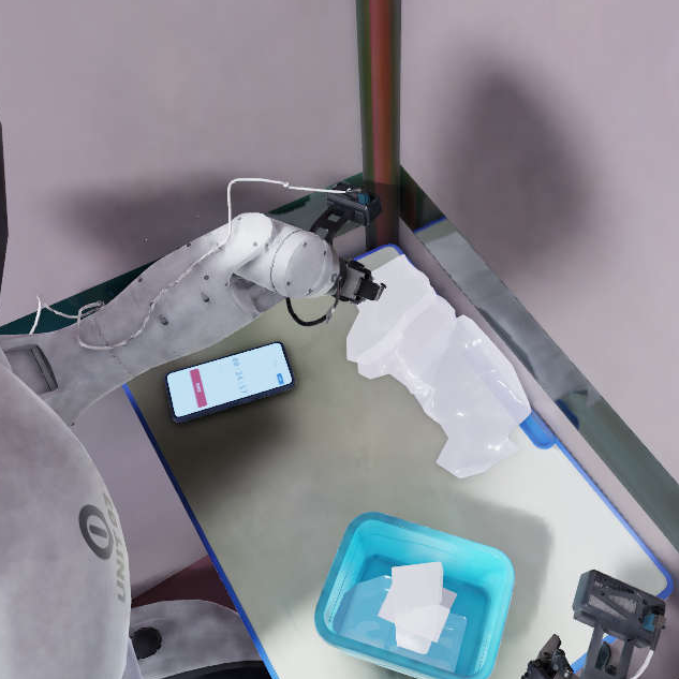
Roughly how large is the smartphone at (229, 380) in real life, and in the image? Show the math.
Physical span ≈ 16.5 cm
Edges: (168, 399), (289, 362)
Span in the image = √((289 − 168)² + (399 − 362)²) = 127 px
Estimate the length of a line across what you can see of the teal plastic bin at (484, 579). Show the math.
Physical span ≈ 19.2 cm
Edges: (329, 572), (503, 628)
Span in the image = √((503 − 329)² + (628 − 572)²) = 183 px
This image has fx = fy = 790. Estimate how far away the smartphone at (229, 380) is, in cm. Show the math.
Distance from the camera = focal length × physical span ÷ span in the image = 790 × 16.5 ÷ 127 = 102.6 cm
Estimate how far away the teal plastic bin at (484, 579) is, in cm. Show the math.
Distance from the camera = focal length × physical span ÷ span in the image = 790 × 19.2 ÷ 183 = 82.9 cm
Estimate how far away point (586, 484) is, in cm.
102.4
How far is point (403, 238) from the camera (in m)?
1.24
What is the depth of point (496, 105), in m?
0.84
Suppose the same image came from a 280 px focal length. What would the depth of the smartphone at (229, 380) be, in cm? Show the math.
Distance from the camera = focal length × physical span ÷ span in the image = 280 × 16.5 ÷ 127 = 36.4 cm
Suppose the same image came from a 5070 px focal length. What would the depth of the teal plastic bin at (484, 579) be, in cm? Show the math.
Distance from the camera = focal length × physical span ÷ span in the image = 5070 × 19.2 ÷ 183 = 531.9 cm
